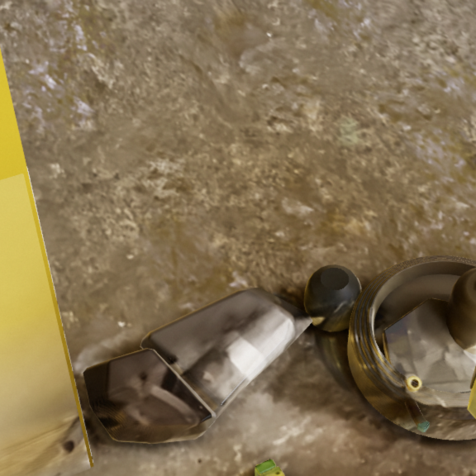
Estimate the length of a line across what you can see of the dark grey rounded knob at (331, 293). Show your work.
Actual size ≈ 7.6 cm
Edges: (319, 328), (341, 266)
Apparent size = √((341 − 319)² + (328 − 266)²) = 66 px
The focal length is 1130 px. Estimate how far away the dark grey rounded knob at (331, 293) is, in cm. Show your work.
Depth = focal length × actual size / apparent size = 1130 × 7.6 / 66 = 130.1 cm
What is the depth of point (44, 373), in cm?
101.4
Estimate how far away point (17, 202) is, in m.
0.845
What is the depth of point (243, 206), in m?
1.402
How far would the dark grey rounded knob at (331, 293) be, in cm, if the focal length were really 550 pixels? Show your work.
Depth = focal length × actual size / apparent size = 550 × 7.6 / 66 = 63.3 cm
